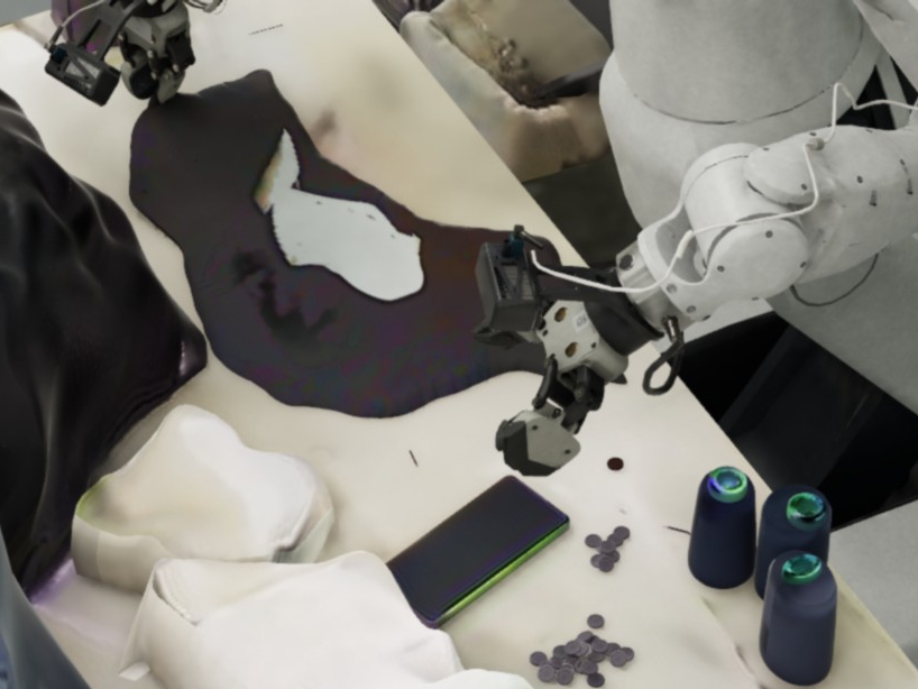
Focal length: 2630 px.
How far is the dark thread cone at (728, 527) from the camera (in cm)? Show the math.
True size ~ 5.4 cm
Endpoints: (691, 527), (756, 527)
Size in the image = 756 - 691 = 65 px
Depth = focal length * true size / size in the image = 2630 * 5.4 / 65 = 218.5 cm
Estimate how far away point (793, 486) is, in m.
2.156
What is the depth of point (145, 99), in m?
2.595
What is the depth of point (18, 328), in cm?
217.7
